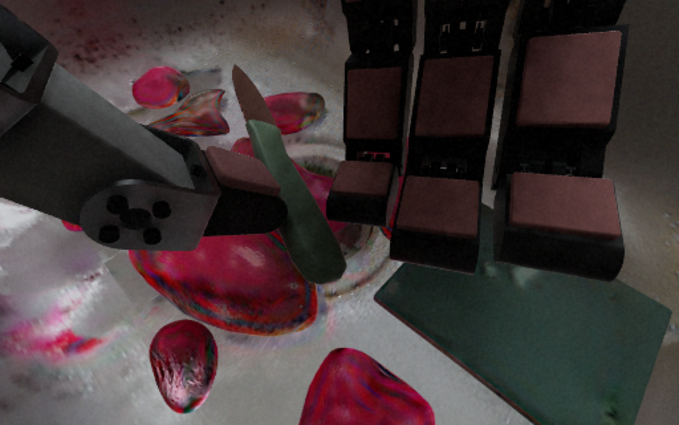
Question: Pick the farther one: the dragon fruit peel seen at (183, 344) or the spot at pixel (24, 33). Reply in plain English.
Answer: Of the dragon fruit peel seen at (183, 344) and the spot at pixel (24, 33), the one with the larger depth is the dragon fruit peel seen at (183, 344).

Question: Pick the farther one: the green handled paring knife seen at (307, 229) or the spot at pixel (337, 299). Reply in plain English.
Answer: Of the green handled paring knife seen at (307, 229) and the spot at pixel (337, 299), the one with the larger depth is the spot at pixel (337, 299).

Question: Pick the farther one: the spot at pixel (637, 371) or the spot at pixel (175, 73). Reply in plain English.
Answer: Of the spot at pixel (637, 371) and the spot at pixel (175, 73), the one with the larger depth is the spot at pixel (175, 73).

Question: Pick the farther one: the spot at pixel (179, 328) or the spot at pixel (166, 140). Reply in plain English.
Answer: Of the spot at pixel (179, 328) and the spot at pixel (166, 140), the one with the larger depth is the spot at pixel (179, 328).

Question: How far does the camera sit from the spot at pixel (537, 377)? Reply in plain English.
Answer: Relative to the camera, the spot at pixel (537, 377) sits at a depth of 11.1 centimetres.

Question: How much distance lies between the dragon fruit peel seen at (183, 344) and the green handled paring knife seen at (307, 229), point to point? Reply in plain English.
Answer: The dragon fruit peel seen at (183, 344) and the green handled paring knife seen at (307, 229) are 7.4 centimetres apart.

